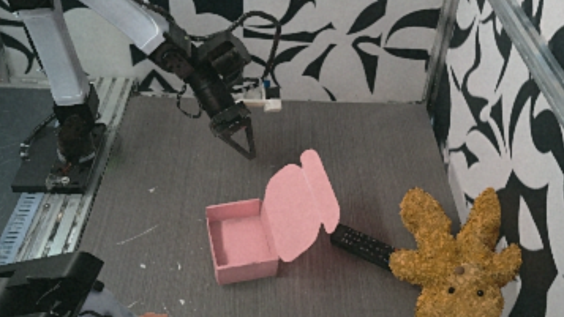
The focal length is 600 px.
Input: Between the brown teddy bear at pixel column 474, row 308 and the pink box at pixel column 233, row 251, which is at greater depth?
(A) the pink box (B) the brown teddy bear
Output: (A)
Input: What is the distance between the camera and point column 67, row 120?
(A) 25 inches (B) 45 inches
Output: (B)
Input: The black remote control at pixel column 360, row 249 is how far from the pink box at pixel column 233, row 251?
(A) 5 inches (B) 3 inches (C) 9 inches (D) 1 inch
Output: (C)
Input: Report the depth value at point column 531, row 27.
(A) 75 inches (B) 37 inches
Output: (B)
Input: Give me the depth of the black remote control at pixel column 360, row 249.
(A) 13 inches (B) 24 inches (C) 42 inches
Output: (C)
